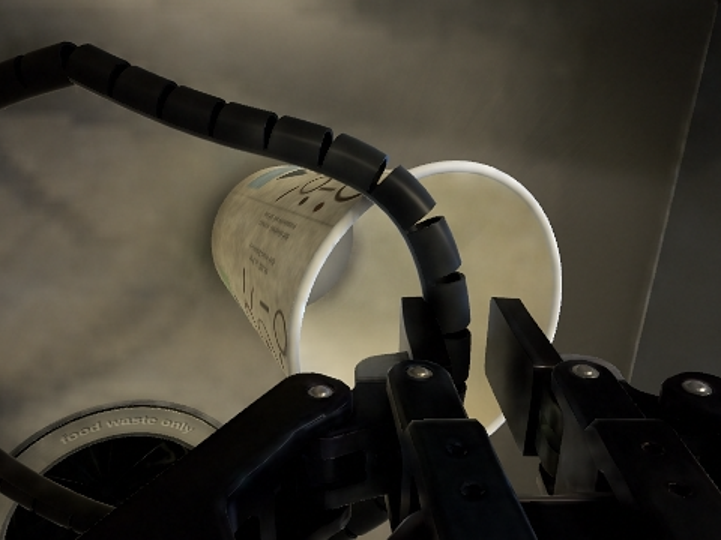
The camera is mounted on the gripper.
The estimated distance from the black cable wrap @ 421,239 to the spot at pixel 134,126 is 5 inches.
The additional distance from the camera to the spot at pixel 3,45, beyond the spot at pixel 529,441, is 3 inches.
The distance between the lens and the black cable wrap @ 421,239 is 6 inches.
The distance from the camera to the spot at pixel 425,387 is 5 inches.
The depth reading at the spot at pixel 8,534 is 11 inches.
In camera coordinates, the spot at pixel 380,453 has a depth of 5 inches.
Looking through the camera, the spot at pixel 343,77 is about 11 inches away.
